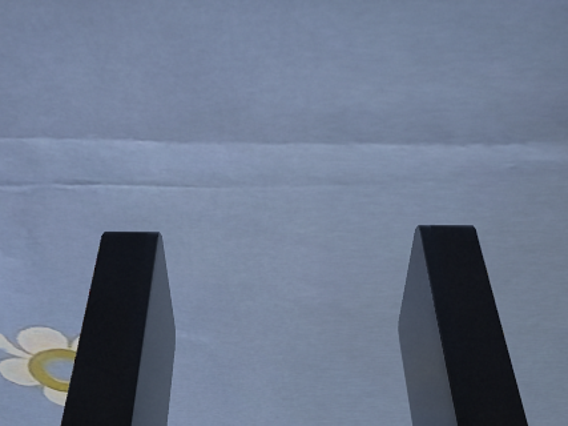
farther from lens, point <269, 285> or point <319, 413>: point <319, 413>
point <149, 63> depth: 18.8 centimeters
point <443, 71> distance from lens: 19.1 centimeters
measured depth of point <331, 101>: 19.8 centimeters
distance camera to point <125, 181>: 22.0 centimeters
